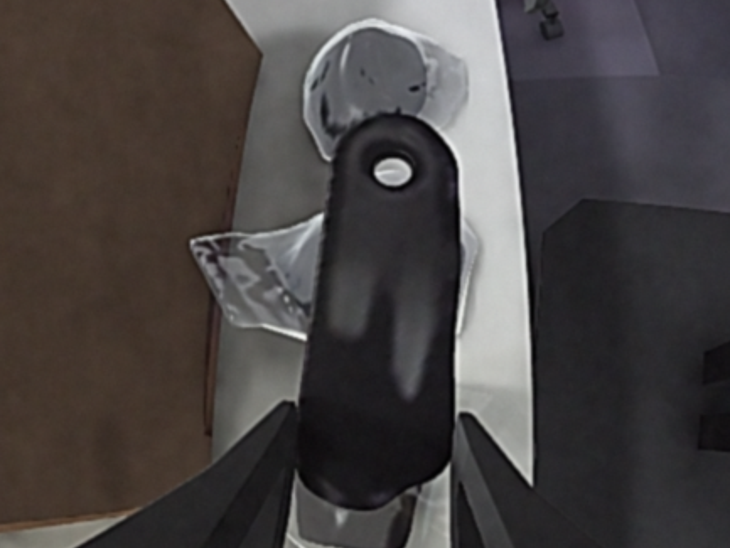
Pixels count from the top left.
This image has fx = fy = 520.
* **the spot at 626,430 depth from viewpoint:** 653 millimeters
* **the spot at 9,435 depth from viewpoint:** 152 millimeters
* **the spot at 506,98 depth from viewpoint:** 302 millimeters
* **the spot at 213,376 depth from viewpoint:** 297 millimeters
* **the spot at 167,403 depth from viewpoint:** 254 millimeters
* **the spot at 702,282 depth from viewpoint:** 677 millimeters
